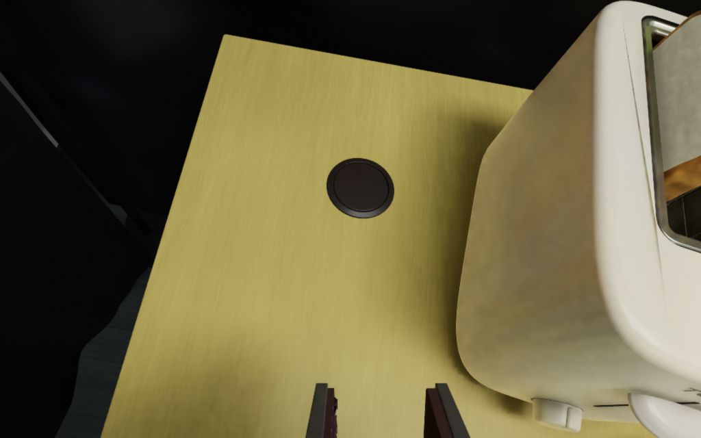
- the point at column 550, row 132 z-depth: 24 centimetres
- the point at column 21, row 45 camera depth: 49 centimetres
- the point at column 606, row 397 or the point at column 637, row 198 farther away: the point at column 606, row 397
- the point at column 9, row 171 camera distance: 50 centimetres
